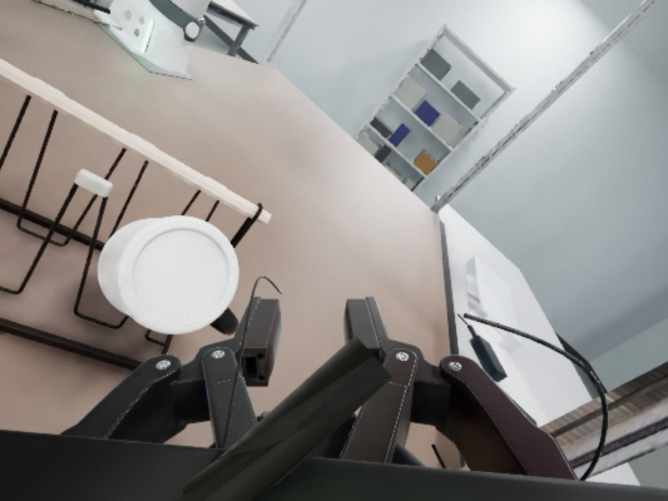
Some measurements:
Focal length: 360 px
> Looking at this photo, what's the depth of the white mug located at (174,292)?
approx. 25.7cm
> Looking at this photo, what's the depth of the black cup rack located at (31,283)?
approx. 32.1cm
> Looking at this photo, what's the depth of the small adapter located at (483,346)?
approx. 93.1cm
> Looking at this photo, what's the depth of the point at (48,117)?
approx. 49.2cm
